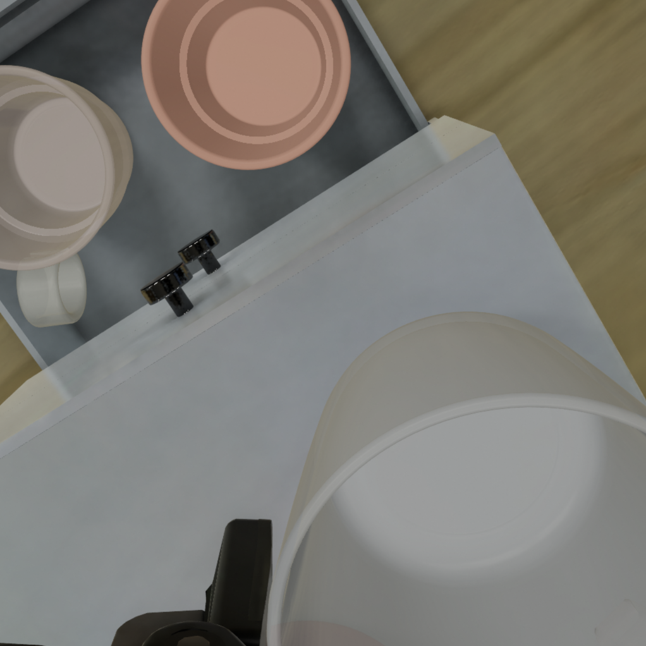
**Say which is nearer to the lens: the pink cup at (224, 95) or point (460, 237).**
Point (460, 237), I think.

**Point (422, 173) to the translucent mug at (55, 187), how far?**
Close to 19.3cm.

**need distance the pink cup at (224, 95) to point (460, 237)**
Approximately 17.1cm.

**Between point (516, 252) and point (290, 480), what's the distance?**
Roughly 7.2cm in a straight line.

